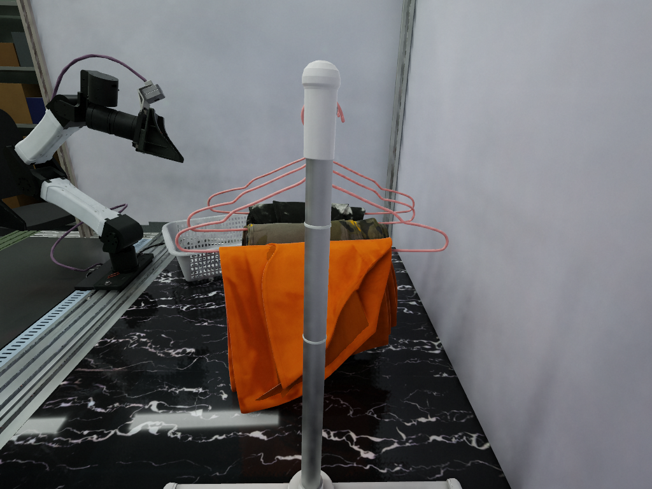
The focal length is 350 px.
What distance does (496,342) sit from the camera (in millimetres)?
506

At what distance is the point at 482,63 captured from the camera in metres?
0.566

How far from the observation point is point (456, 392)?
0.609m

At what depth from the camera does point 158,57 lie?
1.012 m

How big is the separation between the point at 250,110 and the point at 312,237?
2.939ft

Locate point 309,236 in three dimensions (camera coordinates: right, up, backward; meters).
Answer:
(-0.015, 0.007, -0.309)

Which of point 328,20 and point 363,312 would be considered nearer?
point 363,312

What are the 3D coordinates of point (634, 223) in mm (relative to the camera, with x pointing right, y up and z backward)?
(252, 17, -287)

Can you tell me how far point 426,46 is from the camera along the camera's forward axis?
86.8 cm

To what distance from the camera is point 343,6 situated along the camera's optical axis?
0.978 m

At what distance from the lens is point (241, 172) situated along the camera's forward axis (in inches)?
45.22

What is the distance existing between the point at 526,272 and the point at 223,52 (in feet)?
3.241

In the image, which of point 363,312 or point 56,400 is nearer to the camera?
point 363,312

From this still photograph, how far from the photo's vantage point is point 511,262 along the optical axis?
46.9 cm

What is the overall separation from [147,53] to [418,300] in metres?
1.023

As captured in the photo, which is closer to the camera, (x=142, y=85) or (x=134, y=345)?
(x=134, y=345)

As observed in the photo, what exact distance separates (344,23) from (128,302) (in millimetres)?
940
